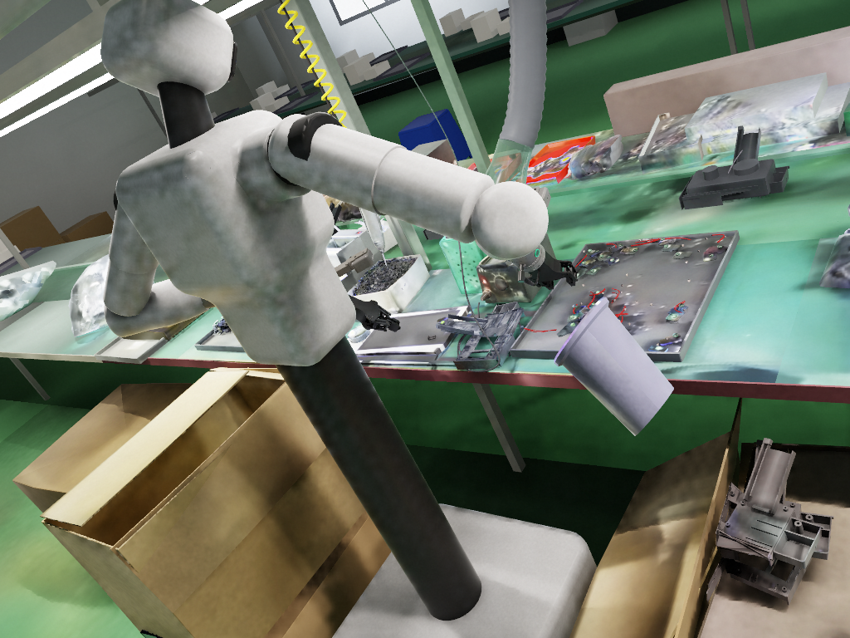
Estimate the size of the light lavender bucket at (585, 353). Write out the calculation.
Physical size ~ 18.0 cm
Edges: (576, 326), (663, 405)
Apparent size = sqrt((663 - 576)**2 + (405 - 326)**2) = 118 px
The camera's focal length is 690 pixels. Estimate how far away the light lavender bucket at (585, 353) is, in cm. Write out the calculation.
Depth = focal length * physical size / apparent size = 690 * 18.0 / 118 = 105.3 cm
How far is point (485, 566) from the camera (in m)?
1.52
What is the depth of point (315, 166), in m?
0.86
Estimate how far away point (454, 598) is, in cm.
141.0
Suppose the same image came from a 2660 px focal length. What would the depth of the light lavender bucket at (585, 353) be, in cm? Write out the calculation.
Depth = focal length * physical size / apparent size = 2660 * 18.0 / 118 = 405.8 cm
